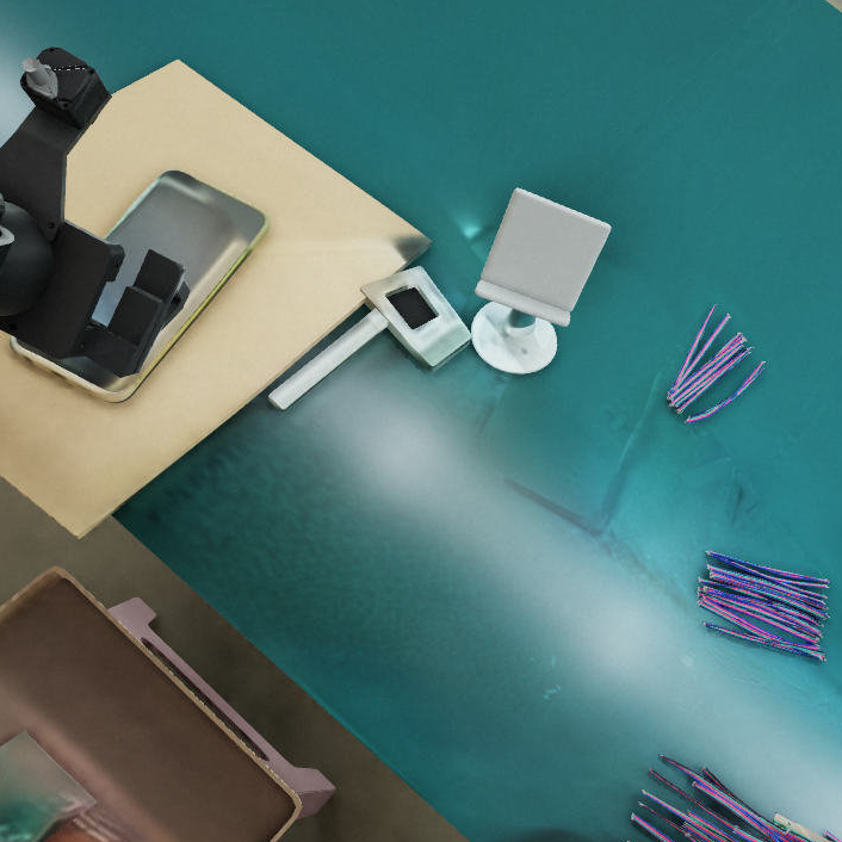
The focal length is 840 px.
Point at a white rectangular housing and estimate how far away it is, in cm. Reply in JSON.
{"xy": [397, 292], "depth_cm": 65.6}
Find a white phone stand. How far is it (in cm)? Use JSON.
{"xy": [545, 251], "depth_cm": 56.5}
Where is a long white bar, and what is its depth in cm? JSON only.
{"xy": [298, 389], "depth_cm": 60.0}
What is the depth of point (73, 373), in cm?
55.2
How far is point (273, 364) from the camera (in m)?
0.602
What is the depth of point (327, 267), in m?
0.645
